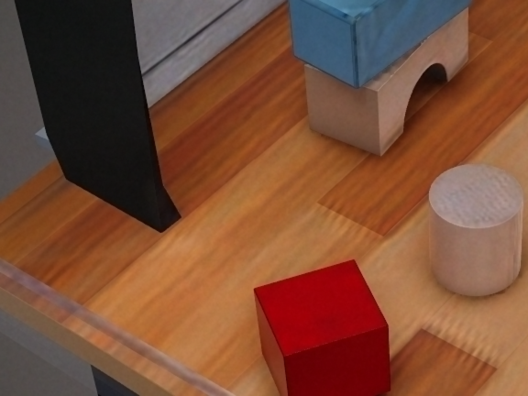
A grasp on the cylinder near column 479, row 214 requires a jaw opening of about 2.8cm.
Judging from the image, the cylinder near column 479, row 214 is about 4.1cm long.
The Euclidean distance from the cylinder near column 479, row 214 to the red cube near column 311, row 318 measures 6.3cm.
